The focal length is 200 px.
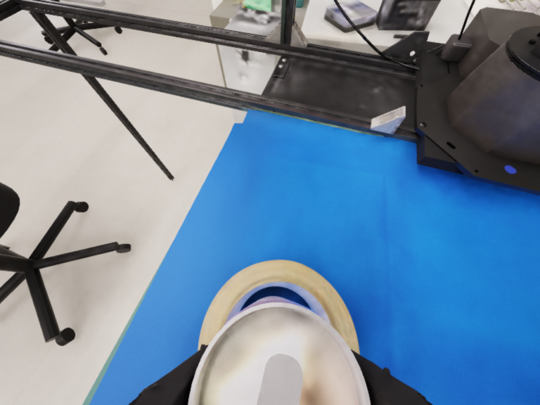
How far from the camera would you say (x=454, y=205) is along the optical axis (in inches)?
9.21

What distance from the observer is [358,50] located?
0.445 m

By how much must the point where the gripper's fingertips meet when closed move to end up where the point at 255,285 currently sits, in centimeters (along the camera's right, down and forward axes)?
(-1.3, -0.3, 6.6)

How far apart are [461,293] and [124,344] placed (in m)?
0.319

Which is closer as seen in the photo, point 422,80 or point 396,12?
point 422,80

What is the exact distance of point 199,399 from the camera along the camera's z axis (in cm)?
5.8

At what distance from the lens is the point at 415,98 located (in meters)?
0.276

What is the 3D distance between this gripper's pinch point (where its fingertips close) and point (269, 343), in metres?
0.026

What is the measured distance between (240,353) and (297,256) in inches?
5.95

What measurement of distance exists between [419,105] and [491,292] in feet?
0.766

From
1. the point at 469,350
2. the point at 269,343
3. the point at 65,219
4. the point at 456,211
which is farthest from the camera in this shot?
the point at 65,219

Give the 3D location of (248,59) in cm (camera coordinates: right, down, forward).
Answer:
(-8.3, -55.1, 75.6)

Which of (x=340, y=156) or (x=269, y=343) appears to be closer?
(x=269, y=343)

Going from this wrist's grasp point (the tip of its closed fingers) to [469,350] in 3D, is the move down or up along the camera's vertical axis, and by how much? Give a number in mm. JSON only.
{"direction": "down", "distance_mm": 65}

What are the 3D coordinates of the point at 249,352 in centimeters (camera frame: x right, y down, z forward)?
(-0.7, 4.8, 6.3)

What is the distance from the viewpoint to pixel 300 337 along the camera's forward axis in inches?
2.54

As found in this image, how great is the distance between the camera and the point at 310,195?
0.242 meters

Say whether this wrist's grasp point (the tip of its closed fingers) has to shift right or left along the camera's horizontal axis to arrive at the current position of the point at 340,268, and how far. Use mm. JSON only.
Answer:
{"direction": "right", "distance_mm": 70}

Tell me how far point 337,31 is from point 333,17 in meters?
0.038

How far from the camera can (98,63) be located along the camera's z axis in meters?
0.340

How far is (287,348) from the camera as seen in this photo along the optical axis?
6.3cm

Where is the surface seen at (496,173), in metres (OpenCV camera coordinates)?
(0.250, -0.032, 0.217)

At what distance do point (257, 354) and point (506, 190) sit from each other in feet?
1.153

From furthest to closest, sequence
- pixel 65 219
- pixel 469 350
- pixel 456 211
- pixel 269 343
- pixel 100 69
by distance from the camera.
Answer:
pixel 65 219 → pixel 100 69 → pixel 456 211 → pixel 469 350 → pixel 269 343

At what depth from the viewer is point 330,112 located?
28.1cm

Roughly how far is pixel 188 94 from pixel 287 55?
0.203m

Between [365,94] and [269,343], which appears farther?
[365,94]
